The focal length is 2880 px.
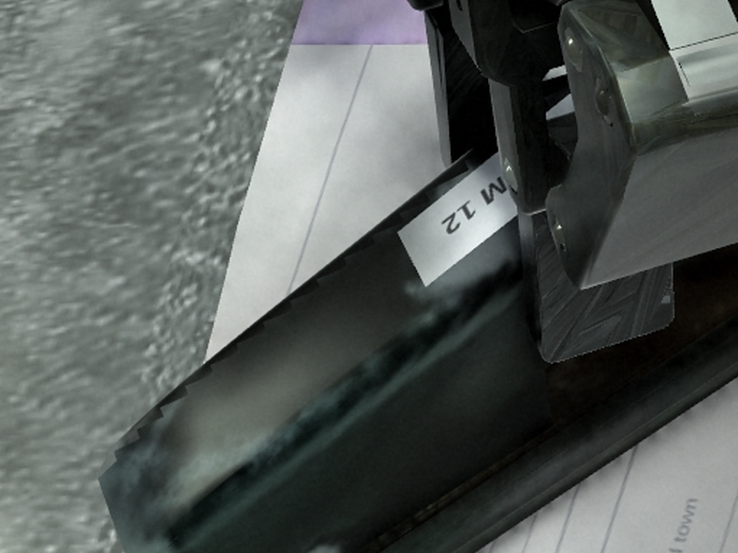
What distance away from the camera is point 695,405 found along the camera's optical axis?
0.454 metres

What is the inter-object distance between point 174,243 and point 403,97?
5.2 centimetres

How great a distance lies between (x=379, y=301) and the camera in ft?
1.433

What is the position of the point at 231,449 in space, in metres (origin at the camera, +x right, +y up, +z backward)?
(-0.021, -0.027, -0.441)

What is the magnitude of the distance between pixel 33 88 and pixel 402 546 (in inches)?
6.30

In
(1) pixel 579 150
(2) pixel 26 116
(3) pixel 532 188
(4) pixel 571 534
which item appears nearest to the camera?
(1) pixel 579 150

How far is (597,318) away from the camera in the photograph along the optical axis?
16.70 inches

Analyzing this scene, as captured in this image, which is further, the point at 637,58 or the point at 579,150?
the point at 579,150

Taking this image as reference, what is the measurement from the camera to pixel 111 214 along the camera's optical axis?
0.548 metres

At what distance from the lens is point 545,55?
0.377 m

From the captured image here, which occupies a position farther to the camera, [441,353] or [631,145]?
[441,353]

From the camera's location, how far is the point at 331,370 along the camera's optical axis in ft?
1.430

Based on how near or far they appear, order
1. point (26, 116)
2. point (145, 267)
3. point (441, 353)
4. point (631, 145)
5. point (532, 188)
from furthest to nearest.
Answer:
point (26, 116)
point (145, 267)
point (441, 353)
point (532, 188)
point (631, 145)

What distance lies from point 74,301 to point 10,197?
0.033 metres

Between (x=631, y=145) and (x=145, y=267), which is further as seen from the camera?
(x=145, y=267)

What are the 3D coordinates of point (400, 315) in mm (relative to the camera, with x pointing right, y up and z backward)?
(5, -6, -433)

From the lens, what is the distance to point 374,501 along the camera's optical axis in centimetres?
45.1

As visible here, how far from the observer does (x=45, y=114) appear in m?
0.570

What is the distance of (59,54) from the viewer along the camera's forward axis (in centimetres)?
57.7

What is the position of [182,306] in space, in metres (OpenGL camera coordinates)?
(-0.034, -0.006, -0.528)

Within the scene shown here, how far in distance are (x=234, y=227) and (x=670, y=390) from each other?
0.112m

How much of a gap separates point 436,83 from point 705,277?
0.054 metres

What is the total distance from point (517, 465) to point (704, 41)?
0.446ft
